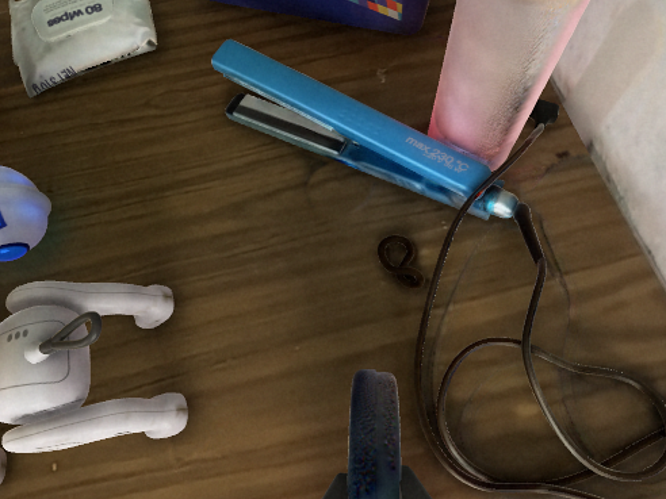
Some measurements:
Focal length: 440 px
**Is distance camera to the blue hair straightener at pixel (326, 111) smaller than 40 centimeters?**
yes

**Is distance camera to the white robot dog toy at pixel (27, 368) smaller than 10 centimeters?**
no

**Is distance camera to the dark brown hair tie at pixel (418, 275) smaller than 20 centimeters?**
no

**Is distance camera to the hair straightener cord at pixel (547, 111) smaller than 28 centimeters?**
no

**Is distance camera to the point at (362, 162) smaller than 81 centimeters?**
yes

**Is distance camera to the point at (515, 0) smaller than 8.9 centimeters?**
no

